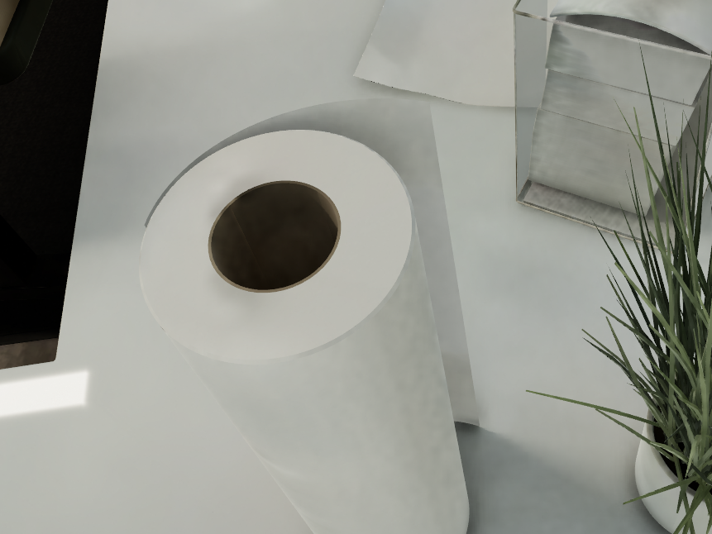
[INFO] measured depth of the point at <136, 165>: 27 in
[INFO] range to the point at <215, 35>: 29 in
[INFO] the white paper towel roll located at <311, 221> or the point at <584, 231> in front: the white paper towel roll located at <311, 221>
